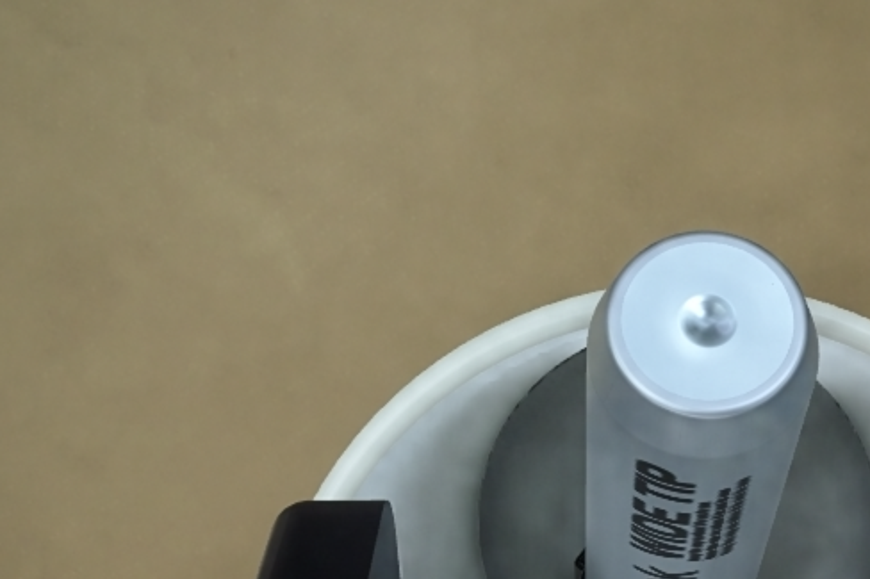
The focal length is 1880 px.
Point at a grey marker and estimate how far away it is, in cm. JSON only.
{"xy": [664, 326], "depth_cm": 16.1}
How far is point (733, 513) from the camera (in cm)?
18.0
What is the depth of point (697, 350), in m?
0.16
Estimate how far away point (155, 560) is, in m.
0.30
